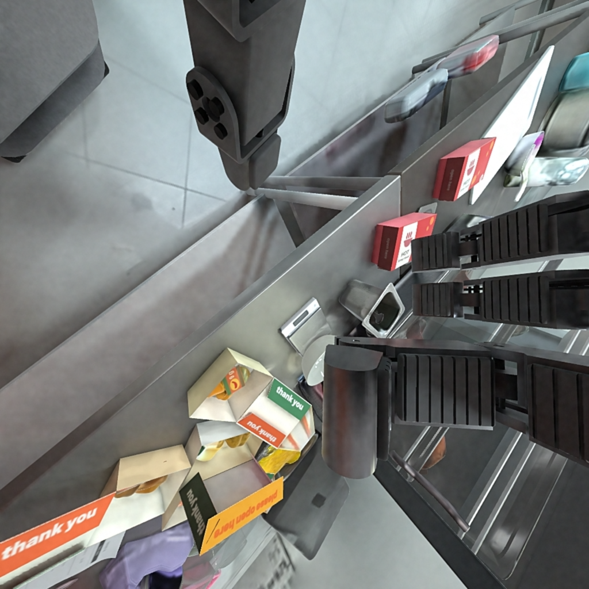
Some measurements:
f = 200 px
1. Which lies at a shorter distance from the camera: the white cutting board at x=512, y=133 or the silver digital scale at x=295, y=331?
The silver digital scale
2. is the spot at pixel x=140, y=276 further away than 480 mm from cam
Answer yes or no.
Yes
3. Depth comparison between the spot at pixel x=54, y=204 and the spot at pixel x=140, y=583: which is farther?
The spot at pixel x=54, y=204
